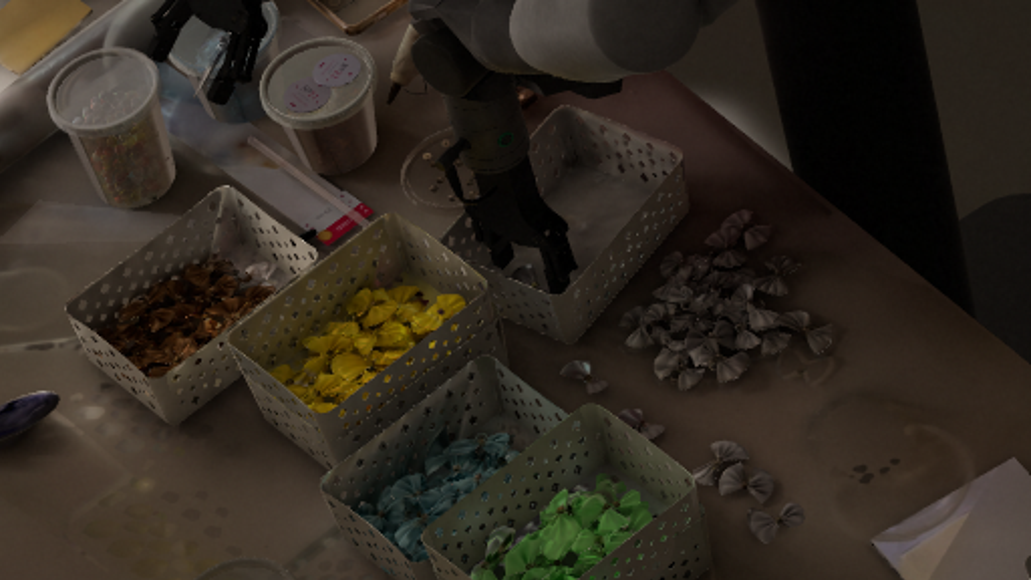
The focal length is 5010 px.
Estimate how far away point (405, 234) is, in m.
4.06
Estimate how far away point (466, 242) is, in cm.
409.6
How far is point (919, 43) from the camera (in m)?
4.12
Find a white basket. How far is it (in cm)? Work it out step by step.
Location: (204, 369)
Endpoints: (107, 374), (291, 232)
Apparent size = √((291 − 107)² + (374 − 232)²) = 232 px
Actual size ≈ 19.2 cm
Depth = focal length × actual size ÷ apparent size = 5010 × 19.2 ÷ 232 = 414.6 cm
